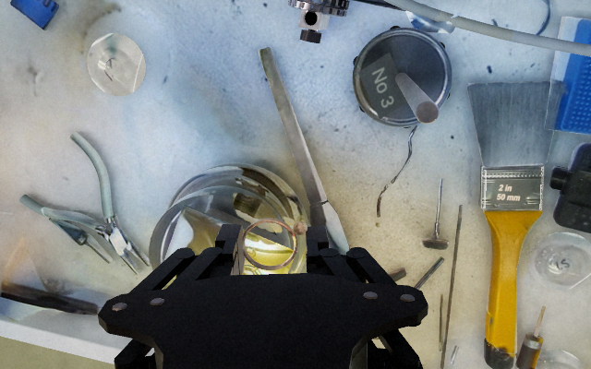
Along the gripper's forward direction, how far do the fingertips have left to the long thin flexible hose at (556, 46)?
47 millimeters or so.
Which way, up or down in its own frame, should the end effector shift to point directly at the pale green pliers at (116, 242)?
In the tool frame, the vertical direction toward the pale green pliers at (116, 242) is down.
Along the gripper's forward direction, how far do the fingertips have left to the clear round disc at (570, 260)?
171 millimeters or so.
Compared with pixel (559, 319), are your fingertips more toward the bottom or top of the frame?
The fingertips are nearer the top of the frame than pixel (559, 319).
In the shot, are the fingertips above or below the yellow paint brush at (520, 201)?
The fingertips appear below the yellow paint brush at (520, 201) in the shot.
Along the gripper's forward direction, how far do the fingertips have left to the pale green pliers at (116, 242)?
224 millimeters or so.
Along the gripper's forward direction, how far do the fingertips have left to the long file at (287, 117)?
210 millimeters or so.
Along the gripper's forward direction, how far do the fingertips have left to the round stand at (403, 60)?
192 millimeters or so.
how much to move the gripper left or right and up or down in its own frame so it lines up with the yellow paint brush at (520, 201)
It's 178 millimeters to the right and 44 millimeters down.
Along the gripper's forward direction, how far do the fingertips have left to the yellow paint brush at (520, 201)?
174 millimeters or so.
